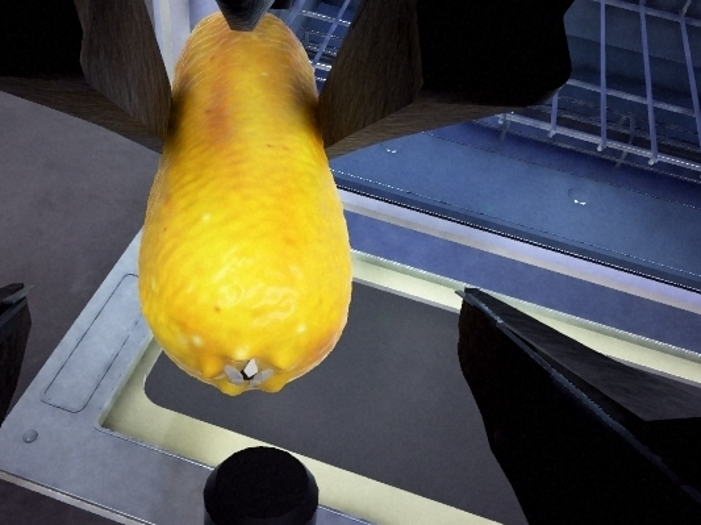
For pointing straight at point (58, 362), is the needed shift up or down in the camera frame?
Needs to go down.

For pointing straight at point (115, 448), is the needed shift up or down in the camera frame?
Needs to go down.

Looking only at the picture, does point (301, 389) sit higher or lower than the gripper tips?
Point (301, 389) is lower in the picture.

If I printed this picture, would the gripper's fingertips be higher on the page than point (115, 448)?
Yes.

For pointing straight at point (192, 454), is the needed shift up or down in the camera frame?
Needs to go down.

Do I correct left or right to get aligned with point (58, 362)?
Going by the photo, left.

